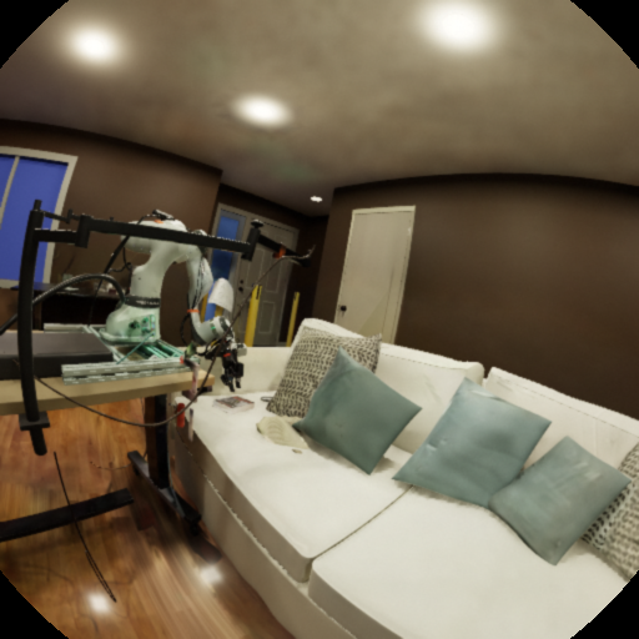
please estimate depth for the point at (428,579)
Answer in centimetres. Digits only. -> 36.7
Tell me which of the point at (382,562) and the beige cloth at pixel (273,427) is more distant from the lens. -> beige cloth at pixel (273,427)
How far from the camera would you say the book at pixel (229,404) is? Answer in centimetres. Digits only. -> 107.0
Which one's further back, the point at (115,446) or the blue pillow at pixel (358,398)? -> point at (115,446)
Range to the point at (302,598)? Answer in centimetres. Digits only. -> 44.1
